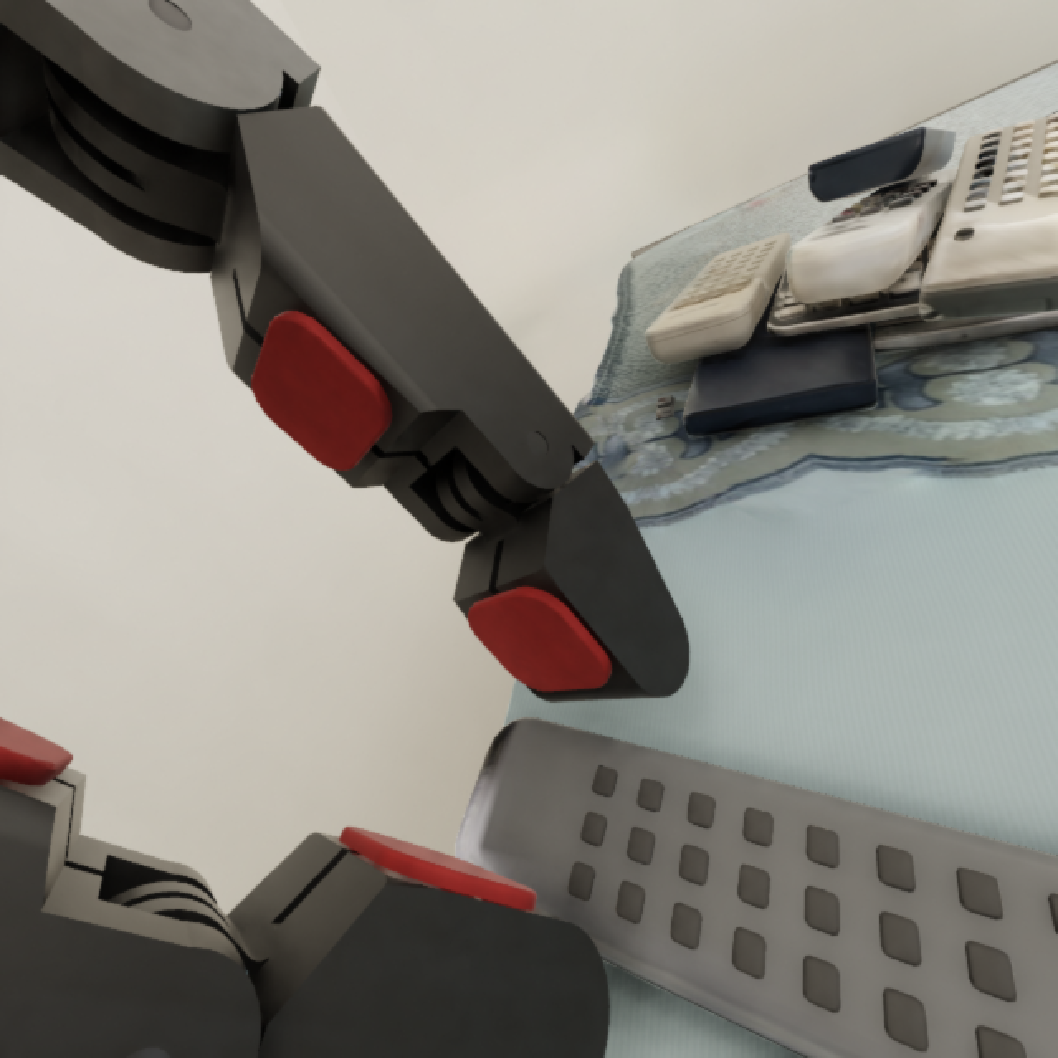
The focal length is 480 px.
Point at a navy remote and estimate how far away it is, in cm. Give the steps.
Position in the image: (865, 161)
Edge pixels: (876, 142), (890, 184)
Span in the image = √((890 − 876)² + (184 − 142)²) = 44 px
Physical span ≈ 1.8 cm
Distance = focal length × physical span / span in the image = 480 × 1.8 / 44 = 19.6 cm
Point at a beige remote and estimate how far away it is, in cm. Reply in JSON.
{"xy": [726, 319], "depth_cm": 24.3}
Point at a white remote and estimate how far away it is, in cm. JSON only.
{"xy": [895, 217], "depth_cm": 20.3}
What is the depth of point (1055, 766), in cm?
10.7
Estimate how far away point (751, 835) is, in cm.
10.4
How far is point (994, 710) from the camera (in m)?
0.12
